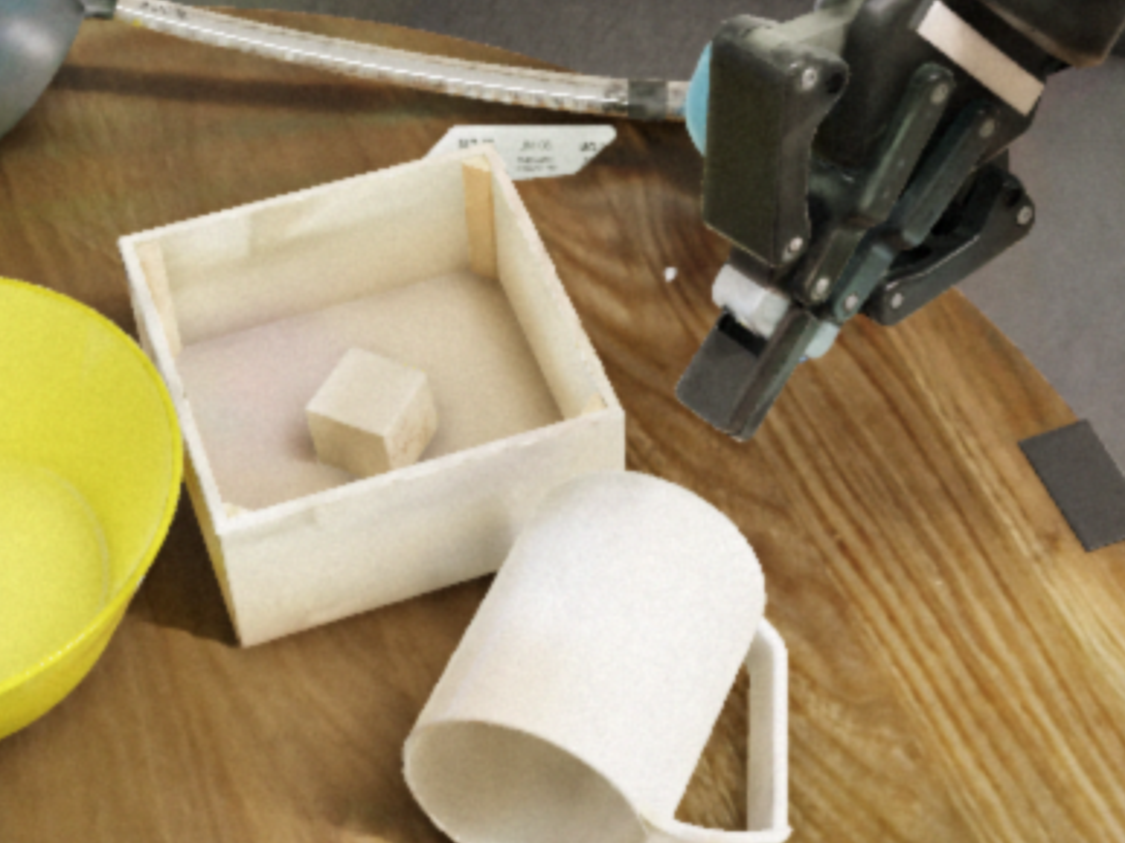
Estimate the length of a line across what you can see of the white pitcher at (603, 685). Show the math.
Physical size ~ 10.8 cm
Opposite edges: (476, 615), (787, 786)
Size in pixels = sqrt((787 - 476)**2 + (786 - 615)**2) = 355 px
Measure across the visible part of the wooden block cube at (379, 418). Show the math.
Physical size ~ 4.3 cm
Opposite edges: (314, 395), (429, 437)
Size in pixels = sqrt((429 - 314)**2 + (437 - 395)**2) = 122 px
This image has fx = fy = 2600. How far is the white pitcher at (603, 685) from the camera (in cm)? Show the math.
Distance = focal length * physical size / size in pixels = 2600 * 10.8 / 355 = 79.1 cm
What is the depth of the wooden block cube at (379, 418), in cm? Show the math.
Distance = focal length * physical size / size in pixels = 2600 * 4.3 / 122 = 91.6 cm
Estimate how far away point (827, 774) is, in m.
0.81
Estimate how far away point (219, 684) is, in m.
0.82
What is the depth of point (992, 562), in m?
0.86
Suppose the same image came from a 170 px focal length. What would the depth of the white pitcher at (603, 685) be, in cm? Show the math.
Distance = focal length * physical size / size in pixels = 170 * 10.8 / 355 = 5.2 cm
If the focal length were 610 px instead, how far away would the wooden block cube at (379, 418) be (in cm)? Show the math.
Distance = focal length * physical size / size in pixels = 610 * 4.3 / 122 = 21.5 cm
